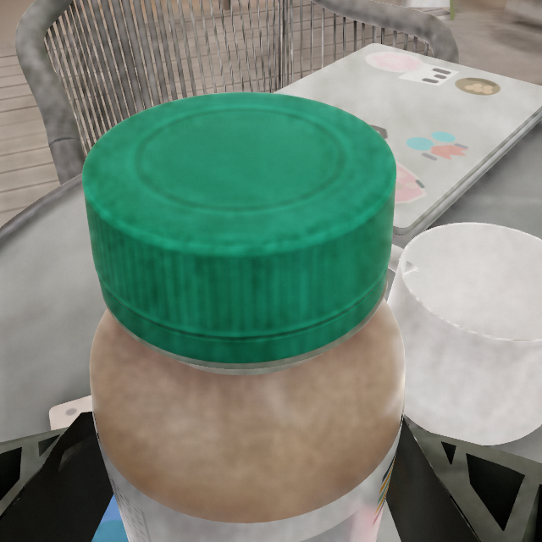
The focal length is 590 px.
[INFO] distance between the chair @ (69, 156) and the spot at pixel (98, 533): 0.509 m
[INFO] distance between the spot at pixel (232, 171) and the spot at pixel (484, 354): 0.210 m
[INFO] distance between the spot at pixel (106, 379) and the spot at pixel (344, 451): 0.035 m
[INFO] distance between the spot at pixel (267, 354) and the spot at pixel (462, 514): 0.032 m
